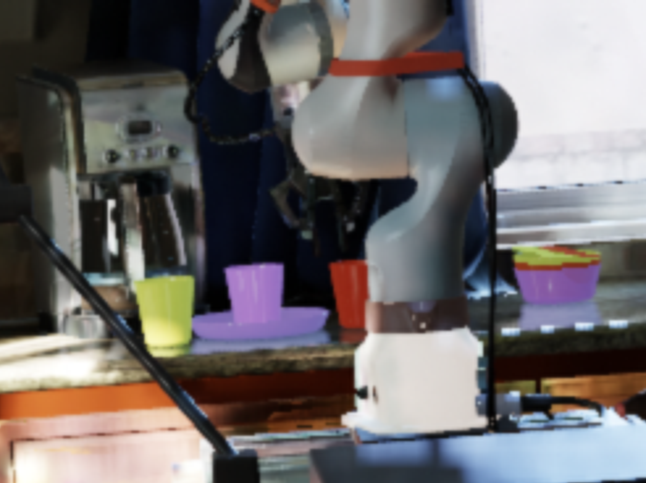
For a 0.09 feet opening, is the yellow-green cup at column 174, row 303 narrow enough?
no
